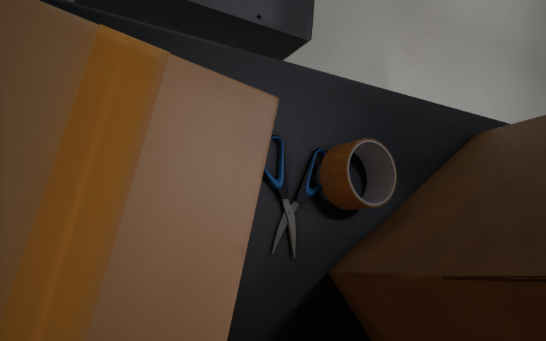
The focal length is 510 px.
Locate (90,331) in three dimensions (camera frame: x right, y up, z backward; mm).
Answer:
(-119, -105, -332)

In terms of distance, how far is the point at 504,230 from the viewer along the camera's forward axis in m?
0.480

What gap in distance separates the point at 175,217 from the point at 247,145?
8.1cm

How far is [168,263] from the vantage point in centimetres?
36.2

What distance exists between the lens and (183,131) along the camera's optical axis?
15.05 inches

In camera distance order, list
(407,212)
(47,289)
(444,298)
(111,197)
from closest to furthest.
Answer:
1. (47,289)
2. (111,197)
3. (444,298)
4. (407,212)

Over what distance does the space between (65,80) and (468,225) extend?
413 millimetres

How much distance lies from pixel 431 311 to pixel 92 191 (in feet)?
1.171

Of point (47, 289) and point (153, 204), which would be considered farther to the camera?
point (153, 204)

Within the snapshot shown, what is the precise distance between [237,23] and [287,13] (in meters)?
0.132

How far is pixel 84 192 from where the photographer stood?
344mm

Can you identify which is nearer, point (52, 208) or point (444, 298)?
point (52, 208)

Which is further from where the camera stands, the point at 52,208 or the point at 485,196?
the point at 485,196

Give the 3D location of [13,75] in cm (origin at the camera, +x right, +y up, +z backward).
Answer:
(-17.1, 6.3, -33.6)

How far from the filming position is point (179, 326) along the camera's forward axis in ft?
1.177

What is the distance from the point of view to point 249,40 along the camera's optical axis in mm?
1277

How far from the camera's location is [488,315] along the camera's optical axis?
0.456 metres

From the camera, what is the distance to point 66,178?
34.0 cm

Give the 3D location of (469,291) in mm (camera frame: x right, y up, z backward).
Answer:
(177, -109, -456)

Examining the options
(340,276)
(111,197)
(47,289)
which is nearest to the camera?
(47,289)

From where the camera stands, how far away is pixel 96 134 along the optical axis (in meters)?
0.353

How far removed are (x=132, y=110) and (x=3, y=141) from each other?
86 millimetres

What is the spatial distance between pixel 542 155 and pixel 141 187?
46.4 centimetres
